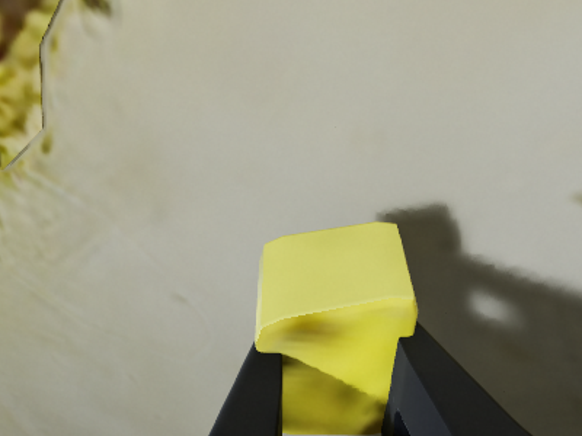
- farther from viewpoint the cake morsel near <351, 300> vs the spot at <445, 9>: the spot at <445, 9>
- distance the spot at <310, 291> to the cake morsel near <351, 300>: 6 mm
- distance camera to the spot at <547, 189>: 171 mm
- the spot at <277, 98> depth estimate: 183 mm
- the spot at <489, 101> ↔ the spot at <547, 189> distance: 31 mm
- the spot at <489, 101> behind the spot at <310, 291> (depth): 81 mm
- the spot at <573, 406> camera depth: 213 mm
